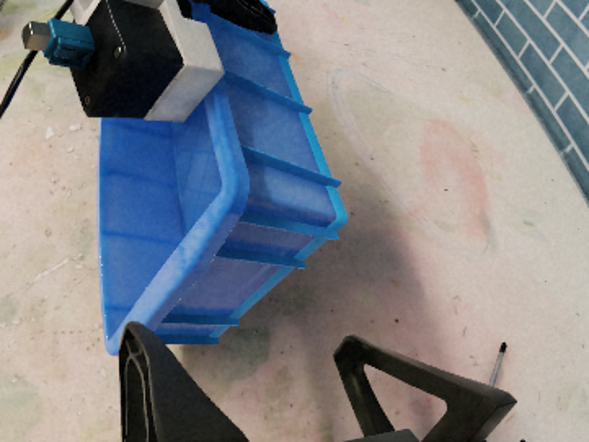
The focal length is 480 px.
<question>Would you say the point at (43, 406) lies more than 60 centimeters from where the camera is? Return a boolean.</question>
<answer>False</answer>
<question>Tell me how far into the scene the point at (420, 113) sits, measured from the camera. [centimeters]</question>
<answer>52.0</answer>
<question>Looking at this photo, what's the depth of the point at (108, 348) in centimeters?</question>
<answer>22.2</answer>
<question>ok so the point at (36, 48) and the point at (584, 251), which one is further away from the camera in this shot</question>
<answer>point at (584, 251)</answer>
